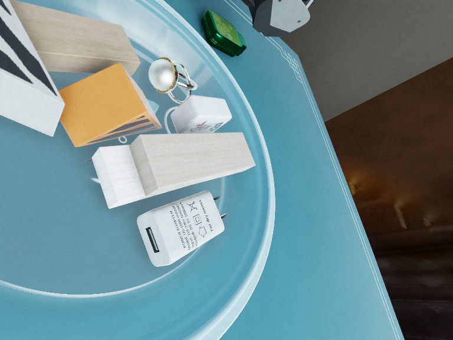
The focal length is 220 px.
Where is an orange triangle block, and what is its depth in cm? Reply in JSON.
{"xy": [102, 109], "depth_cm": 11.6}
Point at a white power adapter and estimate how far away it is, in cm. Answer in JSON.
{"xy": [173, 228], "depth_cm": 11.3}
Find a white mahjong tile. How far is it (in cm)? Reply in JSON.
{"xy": [196, 110], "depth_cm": 15.0}
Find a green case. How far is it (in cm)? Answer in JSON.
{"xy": [226, 32], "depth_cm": 26.6}
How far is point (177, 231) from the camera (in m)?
0.114
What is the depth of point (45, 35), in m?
0.110
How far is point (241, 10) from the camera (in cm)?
39.6
